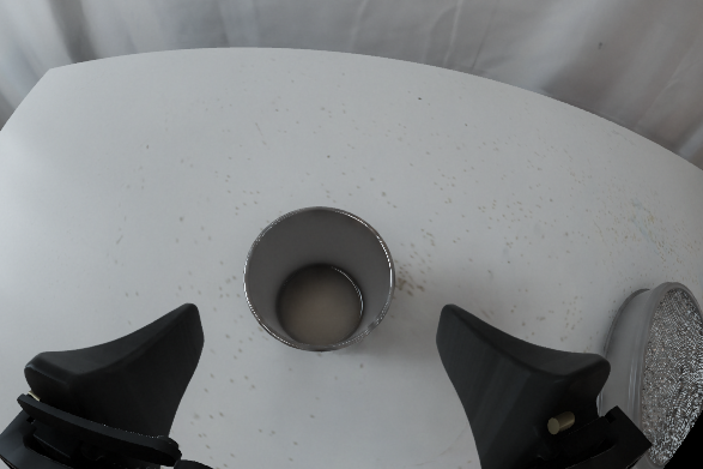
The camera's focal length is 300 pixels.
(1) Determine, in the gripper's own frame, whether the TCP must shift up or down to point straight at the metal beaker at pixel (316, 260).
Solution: down
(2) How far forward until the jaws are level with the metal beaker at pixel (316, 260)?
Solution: 98 mm
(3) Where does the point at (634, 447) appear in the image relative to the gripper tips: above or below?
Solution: below
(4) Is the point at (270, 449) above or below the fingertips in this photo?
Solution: below
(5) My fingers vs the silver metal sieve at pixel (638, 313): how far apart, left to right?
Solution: right by 286 mm
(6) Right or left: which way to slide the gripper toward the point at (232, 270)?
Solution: left
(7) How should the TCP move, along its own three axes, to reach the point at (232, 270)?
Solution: left by 65 mm, down by 21 mm and forward by 100 mm
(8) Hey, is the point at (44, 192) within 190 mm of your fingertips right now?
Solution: no
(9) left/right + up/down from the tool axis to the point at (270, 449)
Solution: left by 34 mm and down by 117 mm
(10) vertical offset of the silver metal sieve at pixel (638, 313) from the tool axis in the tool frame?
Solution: down by 58 mm
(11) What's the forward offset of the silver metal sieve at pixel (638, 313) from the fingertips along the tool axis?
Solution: 22 mm
